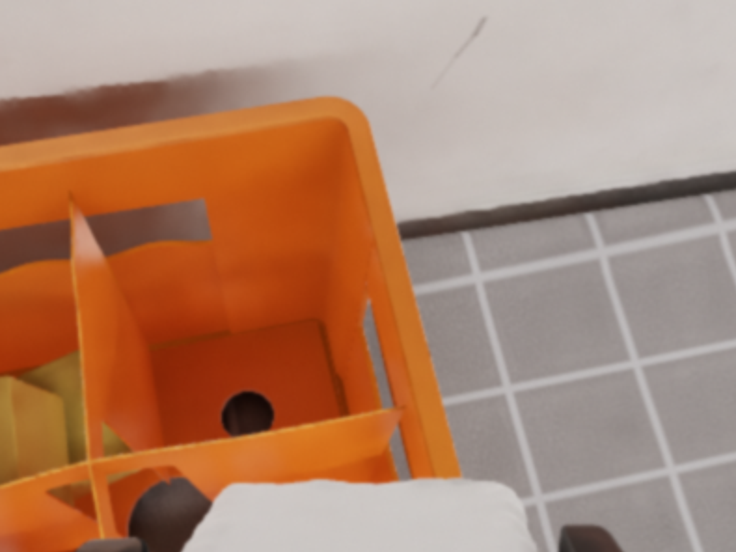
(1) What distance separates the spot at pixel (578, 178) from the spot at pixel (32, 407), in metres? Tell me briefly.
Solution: About 0.215 meters.
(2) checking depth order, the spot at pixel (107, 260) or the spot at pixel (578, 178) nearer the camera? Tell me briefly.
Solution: the spot at pixel (107, 260)
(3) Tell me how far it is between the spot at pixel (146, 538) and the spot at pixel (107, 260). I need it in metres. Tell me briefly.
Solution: Roughly 0.099 meters.
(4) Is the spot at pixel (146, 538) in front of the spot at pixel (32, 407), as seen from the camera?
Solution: no
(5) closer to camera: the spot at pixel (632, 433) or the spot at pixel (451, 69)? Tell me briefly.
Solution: Closer: the spot at pixel (451, 69)
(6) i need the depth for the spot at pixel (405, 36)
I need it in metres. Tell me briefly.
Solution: Roughly 0.229 meters from the viewpoint.
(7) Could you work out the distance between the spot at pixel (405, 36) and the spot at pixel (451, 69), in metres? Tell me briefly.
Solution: About 0.024 meters.
